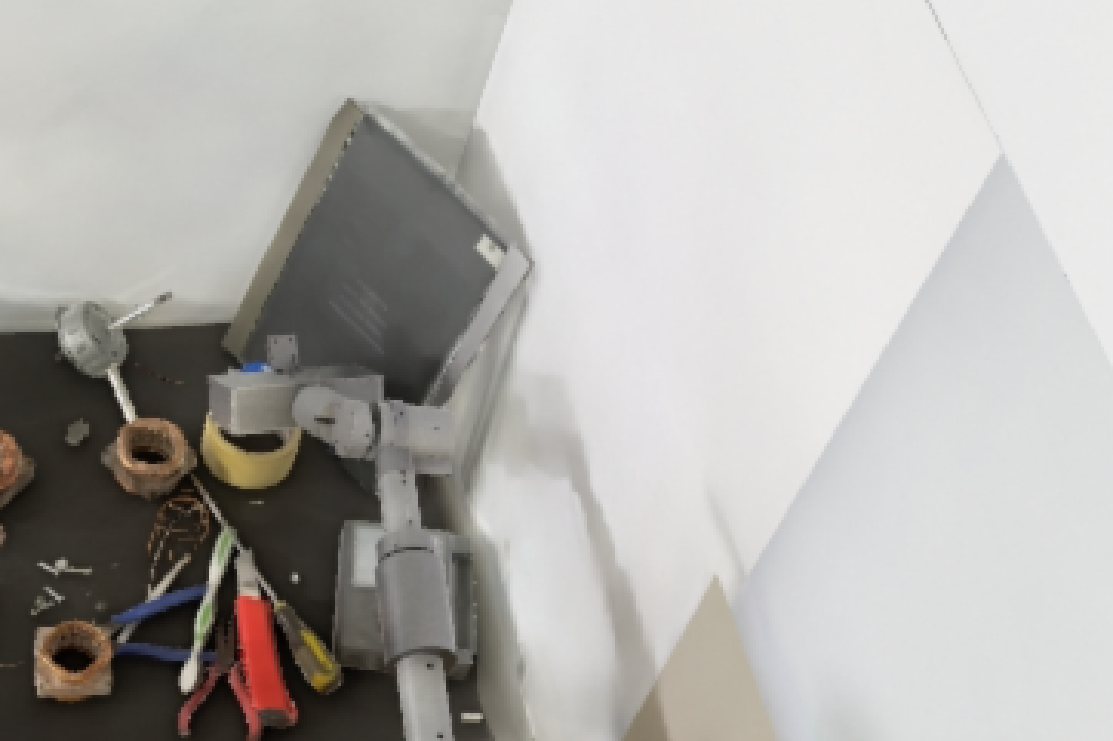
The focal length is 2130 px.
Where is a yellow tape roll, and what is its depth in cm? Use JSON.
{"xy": [250, 462], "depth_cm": 217.7}
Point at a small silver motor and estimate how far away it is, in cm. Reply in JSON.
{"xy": [90, 324], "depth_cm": 220.1}
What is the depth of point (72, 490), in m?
2.149
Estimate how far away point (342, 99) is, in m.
2.149
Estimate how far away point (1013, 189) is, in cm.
132.2
